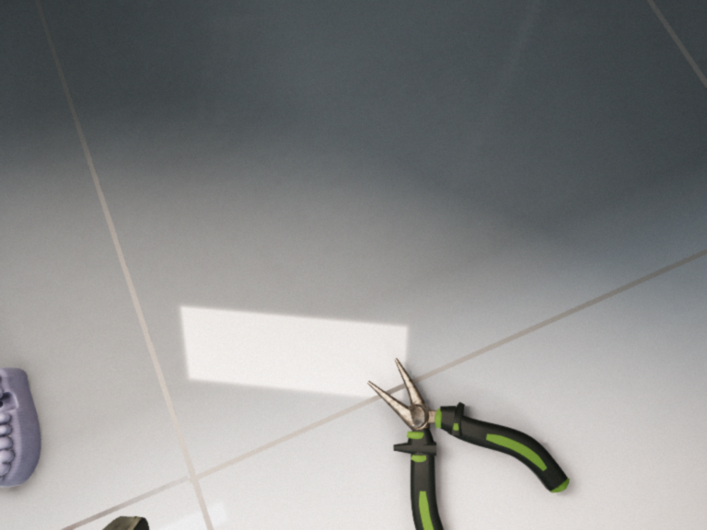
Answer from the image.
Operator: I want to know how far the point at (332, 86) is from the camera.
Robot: 38.3 cm
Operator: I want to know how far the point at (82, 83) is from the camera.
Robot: 40.5 cm
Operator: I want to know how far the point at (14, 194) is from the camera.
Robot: 39.0 cm
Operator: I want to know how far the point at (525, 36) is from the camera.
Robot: 37.7 cm
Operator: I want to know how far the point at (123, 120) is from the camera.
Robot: 39.4 cm
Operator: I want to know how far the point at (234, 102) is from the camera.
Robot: 38.8 cm
